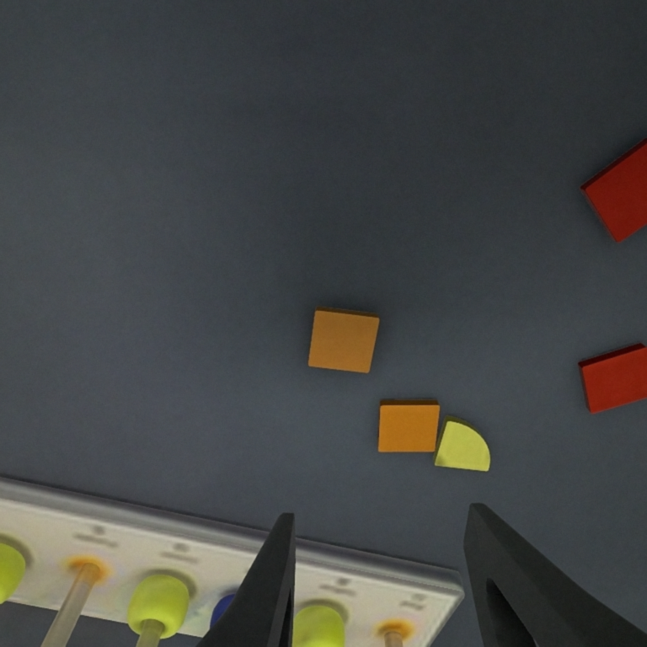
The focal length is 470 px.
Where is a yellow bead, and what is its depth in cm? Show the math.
Pixel: (149, 596)
Opposite edges: (130, 600), (186, 611)
Size in the image = sqrt((186 - 130)**2 + (611 - 600)**2) = 57 px
Real size ~ 2.7 cm
Depth = focal length * real size / size in the image = 470 * 2.7 / 57 = 22.3 cm
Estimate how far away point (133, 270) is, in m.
0.175
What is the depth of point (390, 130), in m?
0.153
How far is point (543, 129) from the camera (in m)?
0.152
